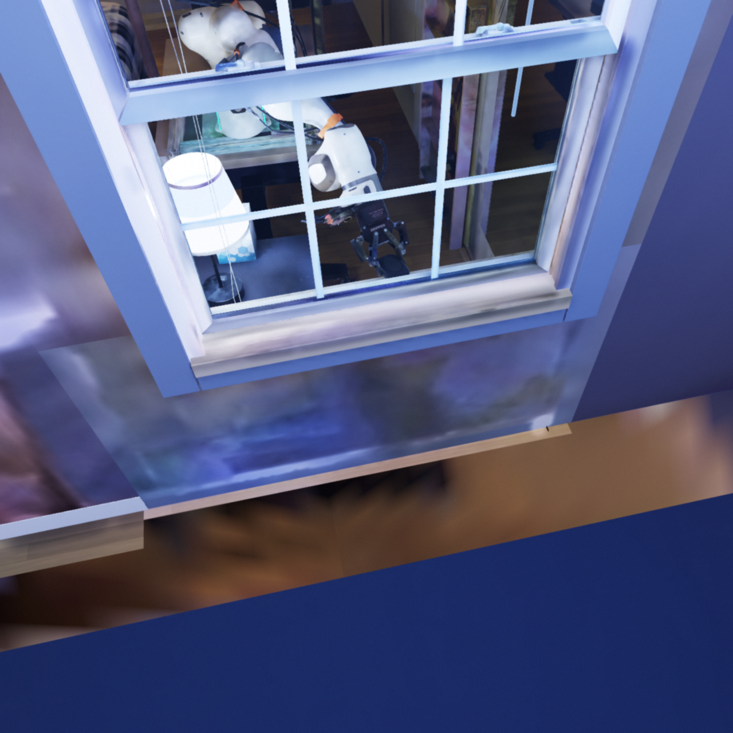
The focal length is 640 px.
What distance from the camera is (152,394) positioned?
1697mm

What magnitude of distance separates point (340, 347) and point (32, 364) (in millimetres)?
733

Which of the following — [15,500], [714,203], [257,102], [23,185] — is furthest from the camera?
[15,500]

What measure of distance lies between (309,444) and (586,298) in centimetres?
96.7

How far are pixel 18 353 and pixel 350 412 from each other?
0.908 metres

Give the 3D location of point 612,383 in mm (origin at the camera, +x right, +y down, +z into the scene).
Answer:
(824, 57, 2148)

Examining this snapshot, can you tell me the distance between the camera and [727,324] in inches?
79.40

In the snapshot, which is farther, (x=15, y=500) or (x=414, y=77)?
(x=15, y=500)

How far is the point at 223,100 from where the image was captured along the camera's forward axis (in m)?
1.007

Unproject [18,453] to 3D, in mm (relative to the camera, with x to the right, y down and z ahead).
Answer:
(-964, 242, 1774)

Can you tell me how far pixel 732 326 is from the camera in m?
2.030

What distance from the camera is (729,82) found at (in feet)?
4.299

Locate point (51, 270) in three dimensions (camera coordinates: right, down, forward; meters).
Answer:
(-0.649, -0.198, 1.323)

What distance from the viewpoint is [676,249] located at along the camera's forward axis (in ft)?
5.519

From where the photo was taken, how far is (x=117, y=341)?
4.984ft

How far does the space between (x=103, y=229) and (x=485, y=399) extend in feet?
4.306

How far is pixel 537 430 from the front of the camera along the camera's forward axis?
2.285 meters

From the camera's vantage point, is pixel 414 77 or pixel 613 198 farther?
pixel 613 198

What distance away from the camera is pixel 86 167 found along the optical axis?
1.012 meters

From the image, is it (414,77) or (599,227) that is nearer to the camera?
(414,77)

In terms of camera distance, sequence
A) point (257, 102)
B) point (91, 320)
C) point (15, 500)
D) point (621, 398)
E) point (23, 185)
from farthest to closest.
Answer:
point (621, 398) → point (15, 500) → point (91, 320) → point (23, 185) → point (257, 102)

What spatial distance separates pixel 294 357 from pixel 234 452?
65.0cm

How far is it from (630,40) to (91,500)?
1.897 meters
